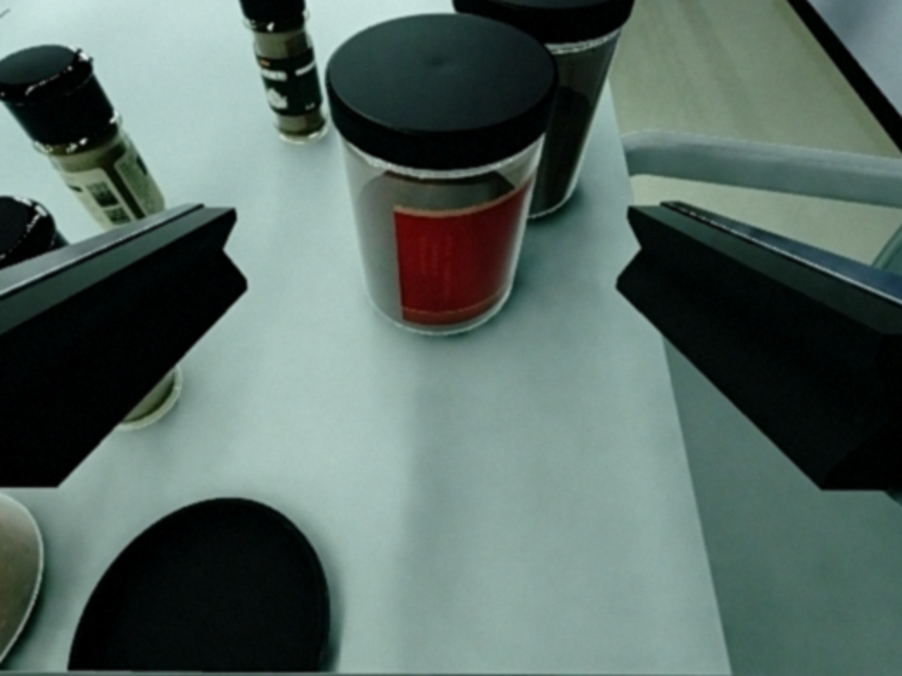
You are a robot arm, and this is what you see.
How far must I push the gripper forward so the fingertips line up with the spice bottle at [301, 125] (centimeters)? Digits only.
22.8

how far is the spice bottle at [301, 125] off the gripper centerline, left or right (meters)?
left 0.087

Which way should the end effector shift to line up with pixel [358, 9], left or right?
left

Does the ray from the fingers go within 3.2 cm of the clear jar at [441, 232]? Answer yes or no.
yes

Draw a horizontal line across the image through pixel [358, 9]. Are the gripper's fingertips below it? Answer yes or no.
yes

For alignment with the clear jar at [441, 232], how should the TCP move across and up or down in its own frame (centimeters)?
right 0.5 / down 1.4

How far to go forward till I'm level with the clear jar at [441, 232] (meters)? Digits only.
0.057

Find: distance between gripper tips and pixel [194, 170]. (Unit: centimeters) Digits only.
26.7

